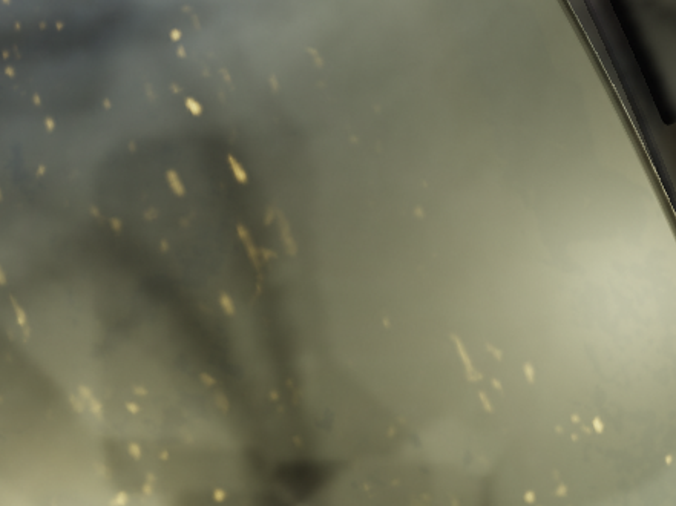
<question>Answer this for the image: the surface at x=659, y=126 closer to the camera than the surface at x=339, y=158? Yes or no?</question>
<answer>No</answer>
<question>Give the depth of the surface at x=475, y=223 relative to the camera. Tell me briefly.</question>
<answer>It's 11.3 centimetres away.</answer>
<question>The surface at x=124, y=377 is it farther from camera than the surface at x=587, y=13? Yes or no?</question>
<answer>No</answer>
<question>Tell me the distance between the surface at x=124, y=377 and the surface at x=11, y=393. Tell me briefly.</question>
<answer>Looks like 1.9 centimetres.</answer>
